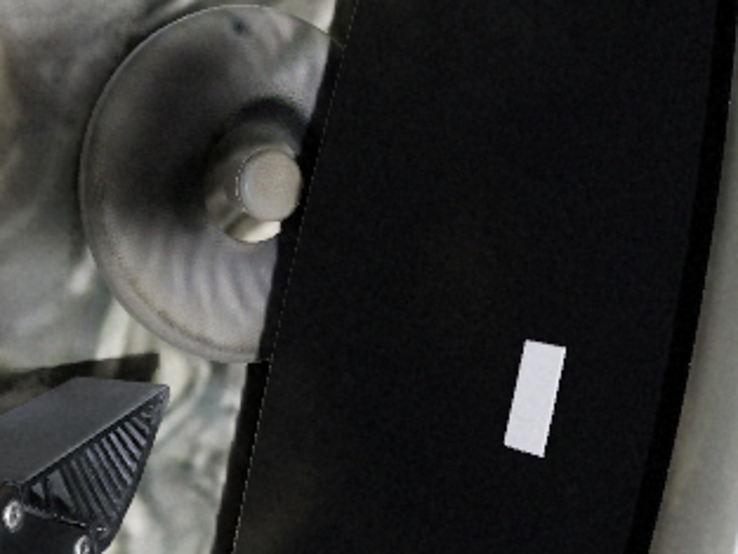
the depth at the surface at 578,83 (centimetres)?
It's 14 centimetres away.

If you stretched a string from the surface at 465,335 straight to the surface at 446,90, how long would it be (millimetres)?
Just about 57 millimetres.

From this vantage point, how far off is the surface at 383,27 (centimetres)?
19 centimetres from the camera.

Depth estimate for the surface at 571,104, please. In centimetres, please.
I'd say 14 centimetres.

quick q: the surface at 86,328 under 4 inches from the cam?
no

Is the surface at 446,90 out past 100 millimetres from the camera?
yes

